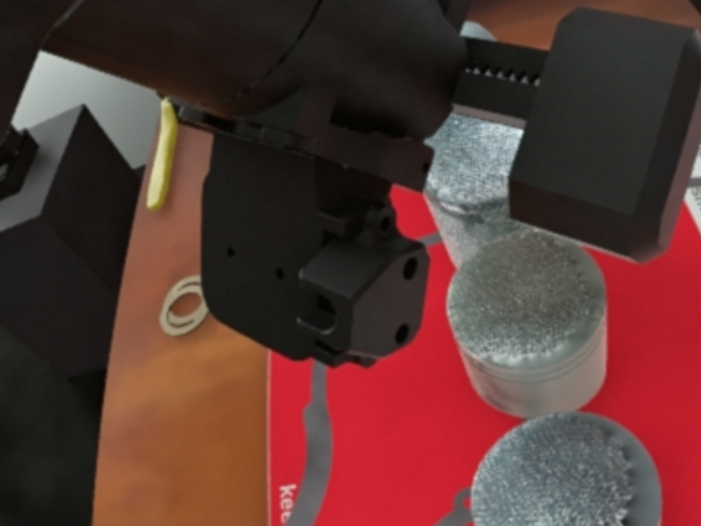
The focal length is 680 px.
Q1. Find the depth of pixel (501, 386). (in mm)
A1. 231 mm.

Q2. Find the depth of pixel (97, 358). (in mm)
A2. 643 mm.

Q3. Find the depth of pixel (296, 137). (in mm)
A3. 150 mm.

